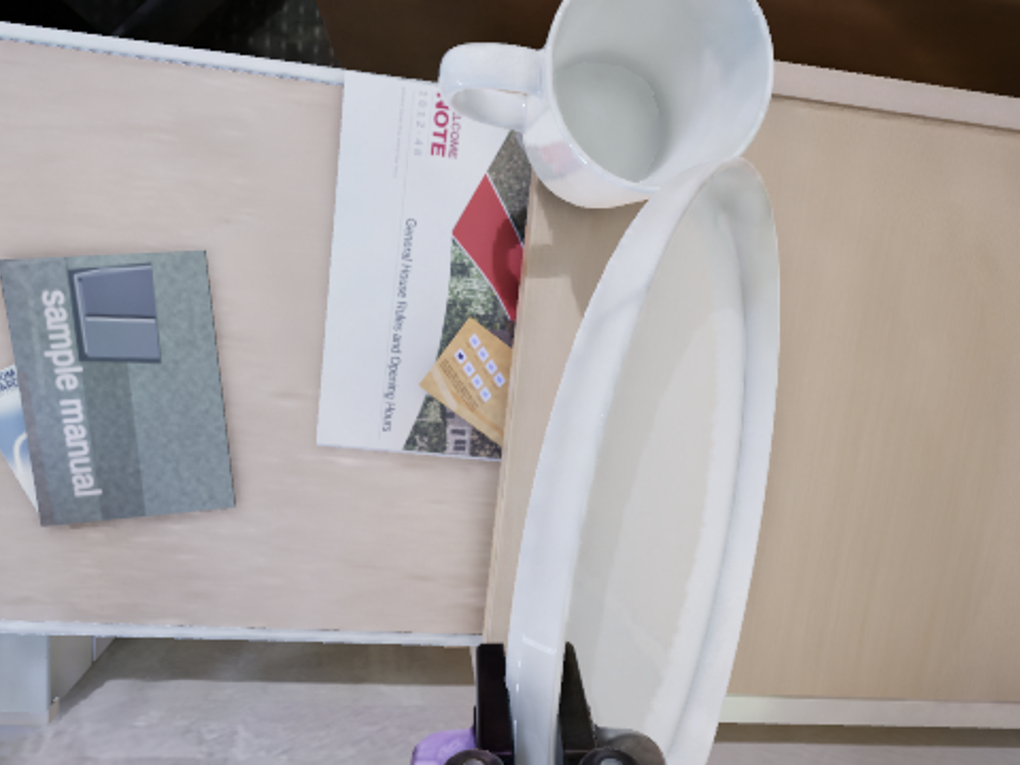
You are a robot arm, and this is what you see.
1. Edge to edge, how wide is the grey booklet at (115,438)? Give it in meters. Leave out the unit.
0.109
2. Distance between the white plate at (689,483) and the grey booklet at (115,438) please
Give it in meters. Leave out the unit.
0.316
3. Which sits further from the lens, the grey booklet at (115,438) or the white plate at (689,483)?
grey booklet
